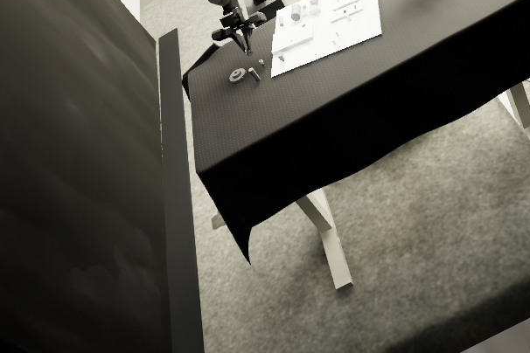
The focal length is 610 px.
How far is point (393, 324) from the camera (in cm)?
210.6
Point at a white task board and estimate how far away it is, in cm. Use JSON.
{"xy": [318, 34], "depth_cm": 200.1}
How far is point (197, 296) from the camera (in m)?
2.574
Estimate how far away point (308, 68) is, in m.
1.912
